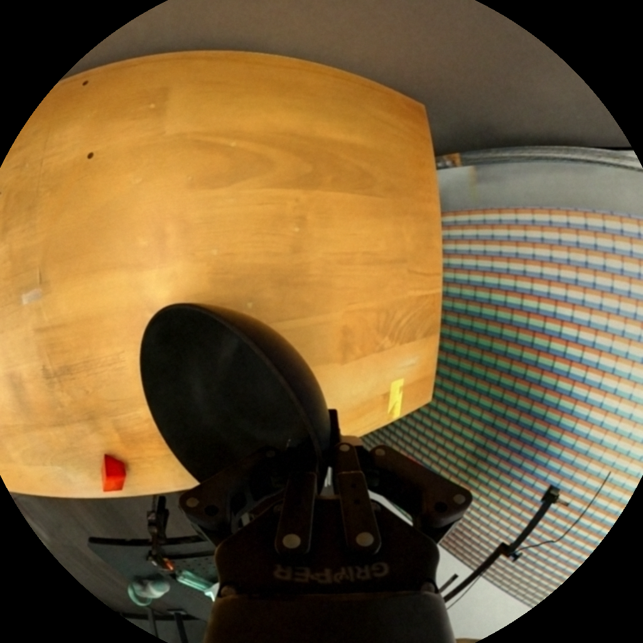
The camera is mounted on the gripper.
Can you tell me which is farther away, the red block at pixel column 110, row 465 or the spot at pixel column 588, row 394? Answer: spot at pixel column 588, row 394
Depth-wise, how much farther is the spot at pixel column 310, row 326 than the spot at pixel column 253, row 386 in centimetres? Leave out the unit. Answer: 10.6
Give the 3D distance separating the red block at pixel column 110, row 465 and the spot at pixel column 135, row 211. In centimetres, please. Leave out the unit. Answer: 30.6
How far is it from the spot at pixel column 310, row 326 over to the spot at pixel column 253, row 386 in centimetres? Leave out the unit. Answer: 12.5
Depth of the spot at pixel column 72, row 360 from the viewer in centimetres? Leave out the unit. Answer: 17.2
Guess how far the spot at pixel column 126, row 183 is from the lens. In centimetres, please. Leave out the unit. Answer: 16.9
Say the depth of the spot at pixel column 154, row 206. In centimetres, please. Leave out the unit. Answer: 19.1
